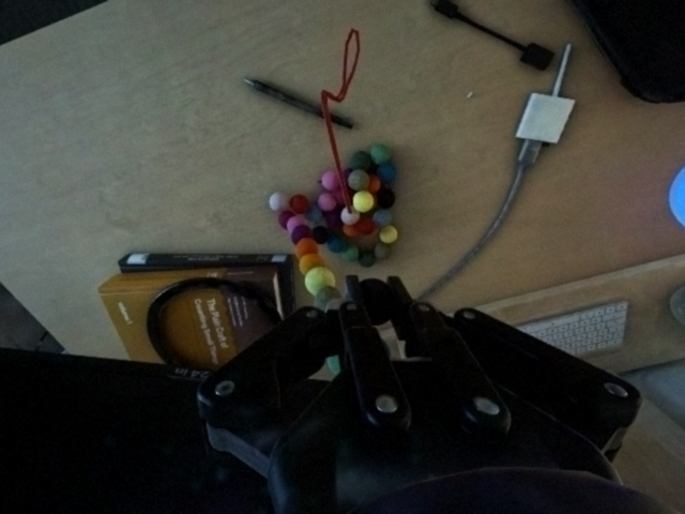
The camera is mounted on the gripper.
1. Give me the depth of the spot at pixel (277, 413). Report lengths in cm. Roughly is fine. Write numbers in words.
Eight centimetres.
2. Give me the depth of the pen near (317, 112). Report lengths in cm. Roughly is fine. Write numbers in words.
Thirty-four centimetres.
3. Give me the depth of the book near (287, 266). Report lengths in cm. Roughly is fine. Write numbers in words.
Forty-one centimetres.
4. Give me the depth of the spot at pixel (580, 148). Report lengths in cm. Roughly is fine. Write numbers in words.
Forty centimetres.
